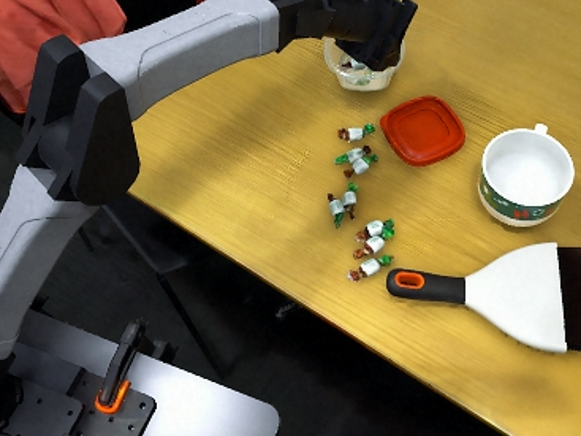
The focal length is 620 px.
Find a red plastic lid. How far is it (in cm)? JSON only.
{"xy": [428, 135], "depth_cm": 94.6}
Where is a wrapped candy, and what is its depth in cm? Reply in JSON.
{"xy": [366, 268], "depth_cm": 82.4}
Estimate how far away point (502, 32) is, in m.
1.064
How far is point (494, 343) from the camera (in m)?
0.788
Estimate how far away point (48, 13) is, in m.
1.038
